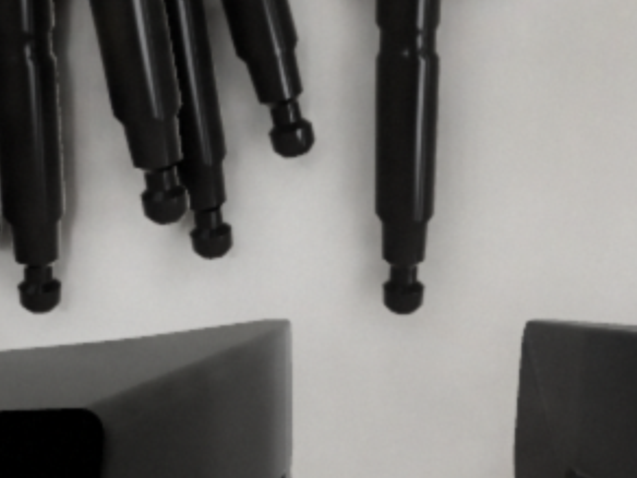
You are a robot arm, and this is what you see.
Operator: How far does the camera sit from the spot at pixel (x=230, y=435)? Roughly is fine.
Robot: 3cm
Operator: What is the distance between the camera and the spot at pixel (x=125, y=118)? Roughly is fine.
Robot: 10cm
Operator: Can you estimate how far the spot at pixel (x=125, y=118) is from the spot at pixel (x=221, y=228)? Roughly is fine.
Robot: 2cm
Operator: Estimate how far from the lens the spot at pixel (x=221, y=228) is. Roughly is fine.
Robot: 12cm
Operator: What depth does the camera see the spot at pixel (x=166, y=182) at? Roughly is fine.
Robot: 11cm
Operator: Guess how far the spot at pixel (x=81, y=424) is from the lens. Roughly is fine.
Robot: 4cm
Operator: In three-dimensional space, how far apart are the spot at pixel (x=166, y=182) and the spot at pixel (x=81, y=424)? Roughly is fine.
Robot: 7cm
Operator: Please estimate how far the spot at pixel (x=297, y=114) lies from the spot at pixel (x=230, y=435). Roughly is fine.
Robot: 8cm
